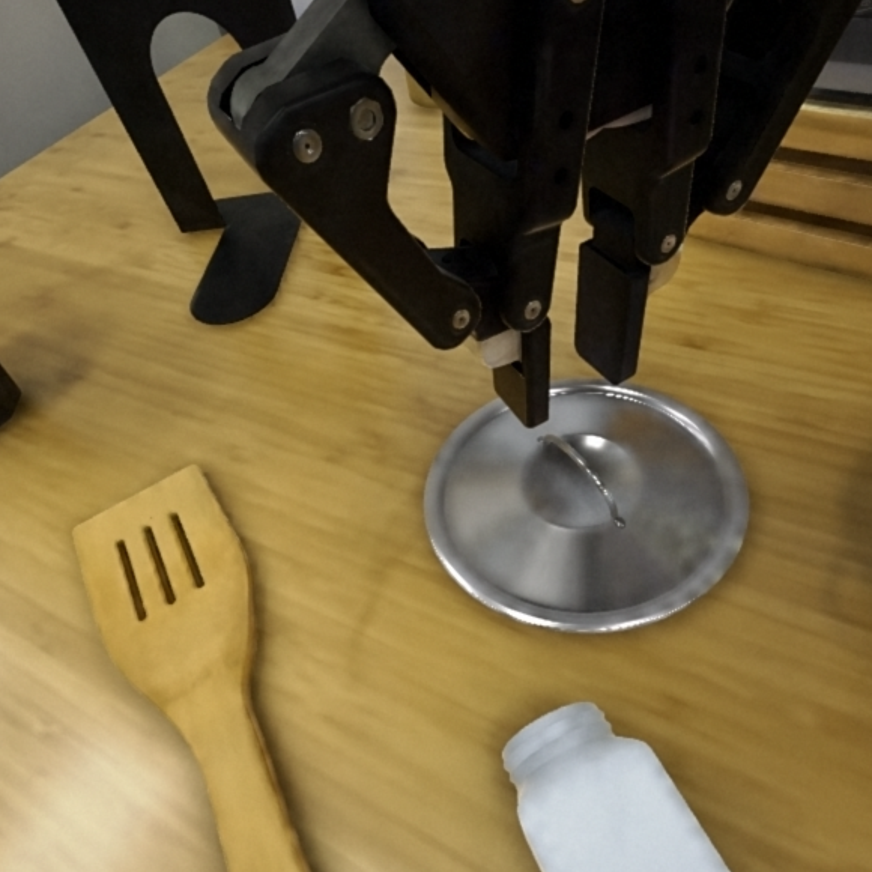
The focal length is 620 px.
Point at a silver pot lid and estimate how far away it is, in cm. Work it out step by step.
Position in the image: (624, 555)
Opposite edges: (423, 505), (748, 505)
Apparent size = 748 − 423 = 325 px
True size ≈ 12.0 cm
Depth = focal length × true size / apparent size = 620 × 12.0 / 325 = 22.9 cm
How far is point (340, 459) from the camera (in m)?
0.27
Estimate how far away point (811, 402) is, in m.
0.25
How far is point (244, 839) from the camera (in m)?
0.18
